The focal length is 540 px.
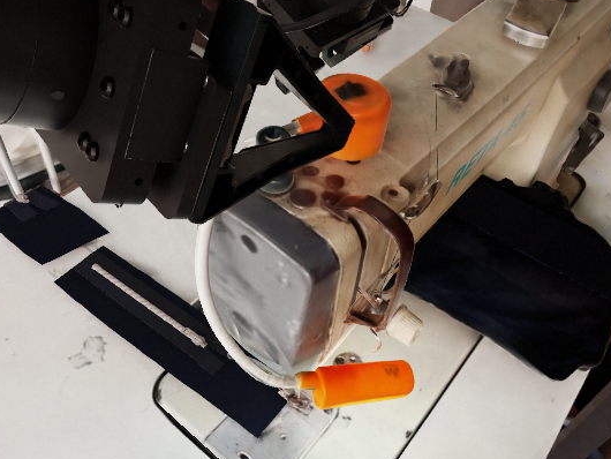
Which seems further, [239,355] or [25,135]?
[25,135]

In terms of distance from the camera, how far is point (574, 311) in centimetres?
42.3

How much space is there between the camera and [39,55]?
0.15m

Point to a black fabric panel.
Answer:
(484, 198)

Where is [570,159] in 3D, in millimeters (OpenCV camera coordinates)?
(253, -67, 500)

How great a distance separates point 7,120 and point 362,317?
202mm

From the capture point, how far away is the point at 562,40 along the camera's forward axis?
388mm

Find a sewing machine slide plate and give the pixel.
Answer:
(299,435)

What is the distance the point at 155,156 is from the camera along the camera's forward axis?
0.16 metres

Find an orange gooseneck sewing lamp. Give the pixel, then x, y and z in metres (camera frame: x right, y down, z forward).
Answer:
(355, 386), at (0.030, 0.093, 0.317)

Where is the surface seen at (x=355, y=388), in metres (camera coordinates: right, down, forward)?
(0.030, 0.094, 0.317)

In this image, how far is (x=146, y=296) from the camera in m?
0.49

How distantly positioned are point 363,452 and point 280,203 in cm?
23.9

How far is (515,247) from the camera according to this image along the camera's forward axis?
0.44m

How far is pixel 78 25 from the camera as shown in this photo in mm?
154

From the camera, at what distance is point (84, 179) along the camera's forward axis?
0.540ft

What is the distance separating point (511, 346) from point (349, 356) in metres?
0.14

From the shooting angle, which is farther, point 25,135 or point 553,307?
point 25,135

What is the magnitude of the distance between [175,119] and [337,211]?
4.61 inches

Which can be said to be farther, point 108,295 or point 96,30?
point 108,295
